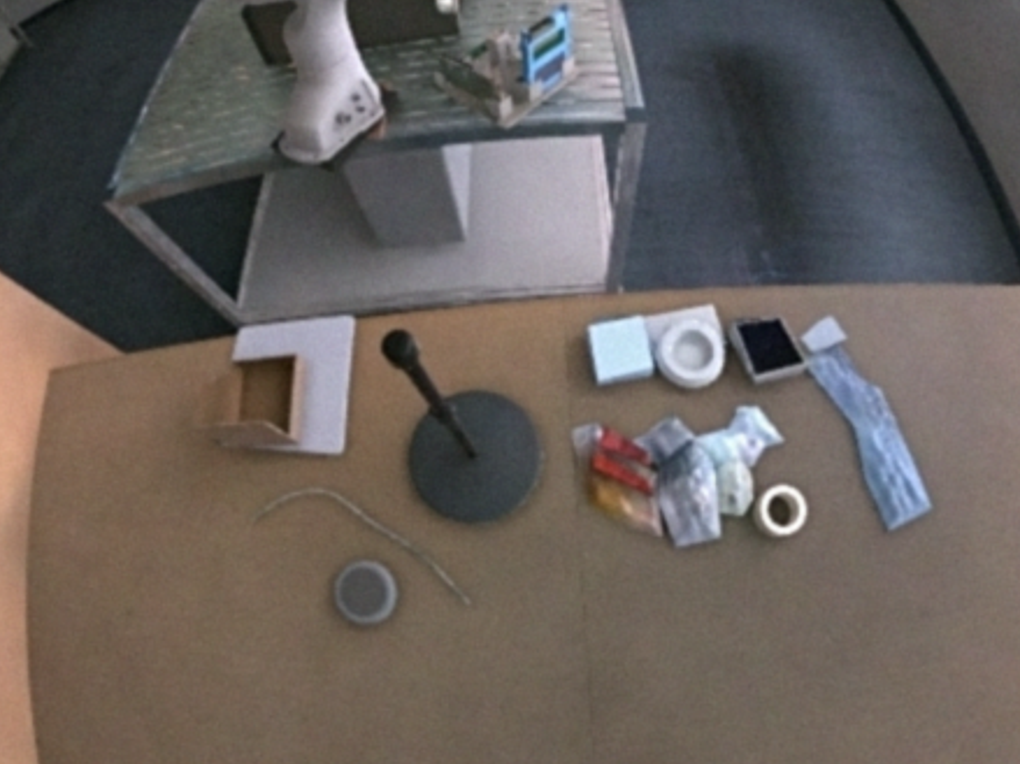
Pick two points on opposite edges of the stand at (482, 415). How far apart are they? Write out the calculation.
Real span: about 16.9 cm
Endpoints: (413, 432), (520, 407)
Span in pixels = sqrt((520 - 413)^2 + (432 - 407)^2) = 110 px
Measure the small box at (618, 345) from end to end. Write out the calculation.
Real span: about 10.9 cm
Endpoints: (612, 315), (625, 380)
Span in pixels = sqrt((625 - 612)^2 + (380 - 315)^2) = 66 px
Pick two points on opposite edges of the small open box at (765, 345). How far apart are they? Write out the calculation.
Real span: about 10.9 cm
Endpoints: (752, 318), (782, 378)
Span in pixels = sqrt((782 - 752)^2 + (378 - 318)^2) = 67 px
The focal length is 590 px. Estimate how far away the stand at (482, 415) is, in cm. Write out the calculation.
Distance from the camera = focal length * real span / span in pixels = 590 * 16.9 / 110 = 90.6 cm
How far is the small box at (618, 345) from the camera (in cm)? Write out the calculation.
Distance from the camera = focal length * real span / span in pixels = 590 * 10.9 / 66 = 97.4 cm
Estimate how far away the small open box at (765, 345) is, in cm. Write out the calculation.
Distance from the camera = focal length * real span / span in pixels = 590 * 10.9 / 67 = 96.0 cm
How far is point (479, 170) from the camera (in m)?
1.772
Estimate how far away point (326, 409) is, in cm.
89.3
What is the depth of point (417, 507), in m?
0.859
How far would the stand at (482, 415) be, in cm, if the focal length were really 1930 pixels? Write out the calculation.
Distance from the camera = focal length * real span / span in pixels = 1930 * 16.9 / 110 = 296.5 cm
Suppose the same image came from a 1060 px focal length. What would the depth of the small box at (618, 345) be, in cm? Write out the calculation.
Distance from the camera = focal length * real span / span in pixels = 1060 * 10.9 / 66 = 175.1 cm
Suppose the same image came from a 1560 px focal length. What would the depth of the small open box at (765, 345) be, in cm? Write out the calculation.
Distance from the camera = focal length * real span / span in pixels = 1560 * 10.9 / 67 = 253.8 cm
